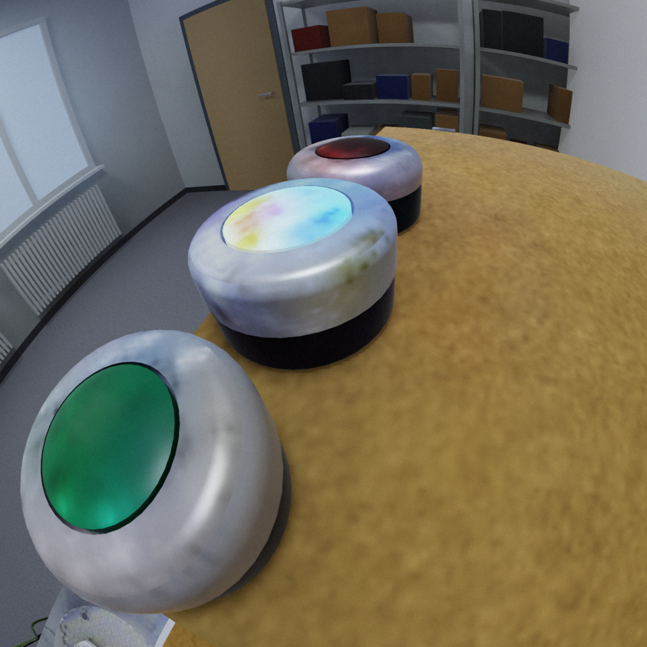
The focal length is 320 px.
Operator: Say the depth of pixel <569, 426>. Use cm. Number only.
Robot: 8
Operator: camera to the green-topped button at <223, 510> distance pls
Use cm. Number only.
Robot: 5
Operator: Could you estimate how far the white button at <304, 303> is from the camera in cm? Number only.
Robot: 8
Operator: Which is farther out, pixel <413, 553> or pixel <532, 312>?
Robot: pixel <532, 312>
